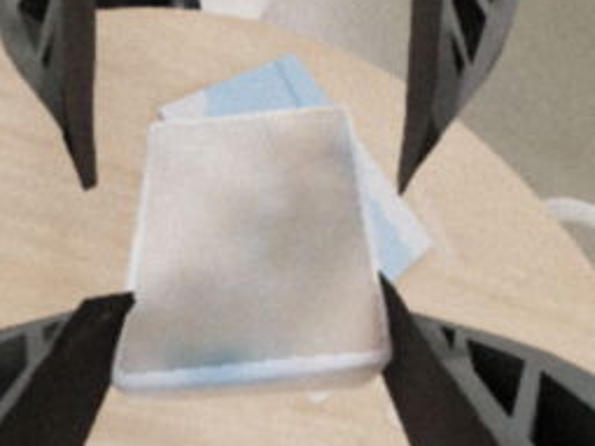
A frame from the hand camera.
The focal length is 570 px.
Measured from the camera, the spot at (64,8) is 0.12 m away.
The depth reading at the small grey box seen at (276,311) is 0.11 m.
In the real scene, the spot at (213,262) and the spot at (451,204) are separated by 0.60 m, point to point.
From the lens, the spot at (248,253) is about 0.12 m away.
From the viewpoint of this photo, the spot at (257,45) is 0.63 m away.
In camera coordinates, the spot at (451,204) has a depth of 0.69 m.
